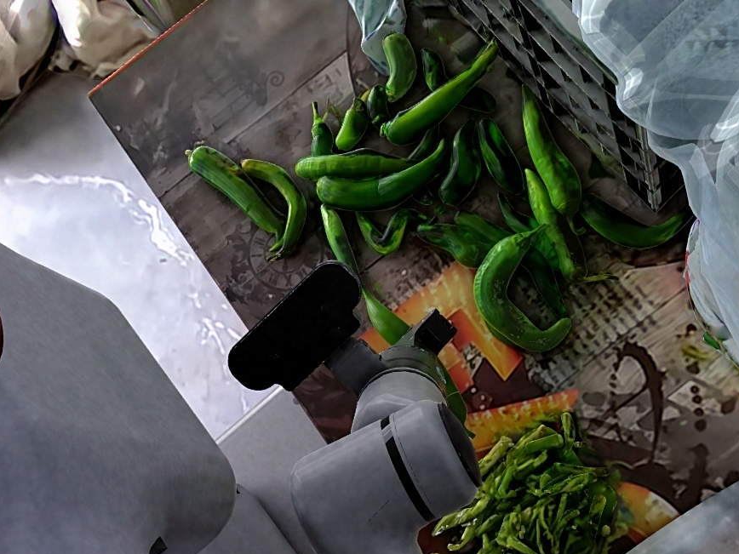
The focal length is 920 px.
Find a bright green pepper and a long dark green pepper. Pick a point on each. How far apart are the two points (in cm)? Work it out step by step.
Bright green pepper: pixel (548, 168), depth: about 79.9 cm
Long dark green pepper: pixel (535, 264), depth: about 79.2 cm
Difference across the image: about 8.5 cm
Depth difference = 79.9 - 79.2 = 0.7 cm
Total distance = sqrt(difference across the image^2 + depth difference^2) = sqrt(8.5^2 + 0.7^2) = 8.5 cm
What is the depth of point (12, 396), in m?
0.394
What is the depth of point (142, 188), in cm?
175.3
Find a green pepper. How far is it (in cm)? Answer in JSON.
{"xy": [527, 223], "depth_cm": 80.4}
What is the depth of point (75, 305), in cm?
55.1
